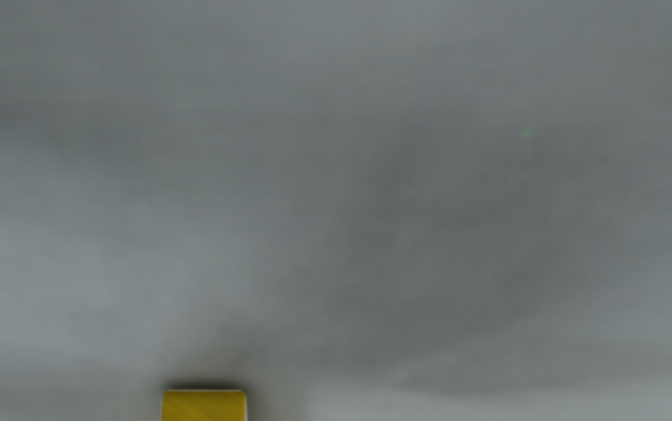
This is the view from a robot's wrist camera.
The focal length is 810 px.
Query: Could you figure out which of point (470, 396) and point (452, 211) is farther away?
A: point (452, 211) B: point (470, 396)
Result: B
Query: In the actual world, point (452, 211) is how far from point (147, 317)?
A: 0.11 m B: 0.04 m C: 0.06 m D: 0.19 m
Result: B
Query: Which is the closer of the two, point (594, 379) or point (147, 317)?
A: point (147, 317) B: point (594, 379)
Result: A
Query: Tell me how far into the scene point (479, 61) sits, measured from the camera.
A: 0.04 m B: 0.05 m C: 0.02 m
Result: B
Query: Give me the depth of point (521, 336).
A: 0.15 m B: 0.10 m
Result: B
Query: Depth estimate for point (404, 292), please.
A: 0.08 m B: 0.04 m C: 0.06 m
Result: A
